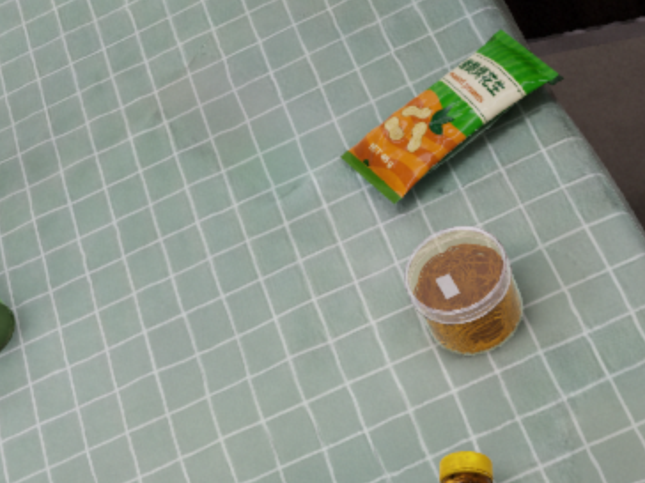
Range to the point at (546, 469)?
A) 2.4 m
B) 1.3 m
B
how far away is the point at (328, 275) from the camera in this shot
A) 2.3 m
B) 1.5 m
B
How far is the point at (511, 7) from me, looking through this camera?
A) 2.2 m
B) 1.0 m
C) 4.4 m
A
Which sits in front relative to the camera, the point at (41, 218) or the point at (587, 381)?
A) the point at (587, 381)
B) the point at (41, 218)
A
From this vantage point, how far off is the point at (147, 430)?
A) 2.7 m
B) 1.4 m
B
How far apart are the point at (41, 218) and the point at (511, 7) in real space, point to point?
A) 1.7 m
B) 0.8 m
B
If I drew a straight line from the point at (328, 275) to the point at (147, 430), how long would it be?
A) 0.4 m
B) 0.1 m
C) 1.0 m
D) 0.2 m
D
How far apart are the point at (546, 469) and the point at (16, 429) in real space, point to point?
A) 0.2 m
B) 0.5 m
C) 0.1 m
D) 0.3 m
B
